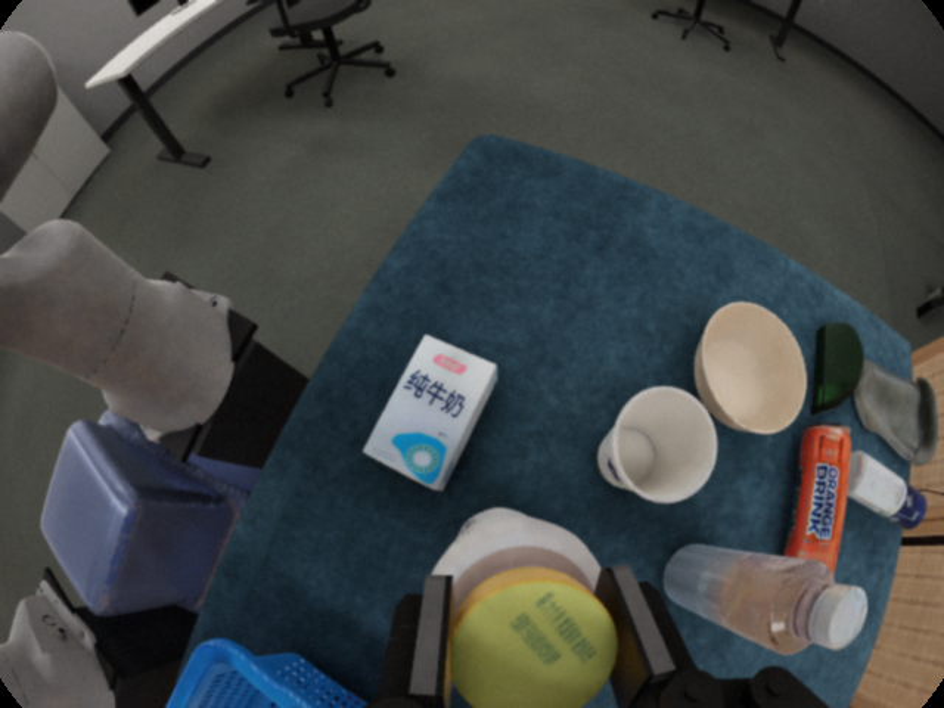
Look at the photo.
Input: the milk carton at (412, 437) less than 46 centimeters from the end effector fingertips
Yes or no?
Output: Yes
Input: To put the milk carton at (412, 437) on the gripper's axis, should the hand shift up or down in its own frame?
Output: down
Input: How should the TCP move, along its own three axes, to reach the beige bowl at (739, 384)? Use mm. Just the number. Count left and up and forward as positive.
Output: (-244, -24, 234)
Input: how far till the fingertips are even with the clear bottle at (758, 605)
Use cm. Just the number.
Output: 3.4
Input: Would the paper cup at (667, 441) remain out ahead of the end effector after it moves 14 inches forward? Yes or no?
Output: No
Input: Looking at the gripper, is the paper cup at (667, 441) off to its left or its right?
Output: right
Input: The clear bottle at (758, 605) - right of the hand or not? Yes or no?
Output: Yes
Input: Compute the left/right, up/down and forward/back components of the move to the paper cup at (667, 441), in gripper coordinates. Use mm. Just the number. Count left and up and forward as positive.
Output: (-143, -56, 191)
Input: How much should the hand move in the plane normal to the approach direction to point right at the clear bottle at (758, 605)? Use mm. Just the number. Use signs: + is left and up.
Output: (-139, -80)
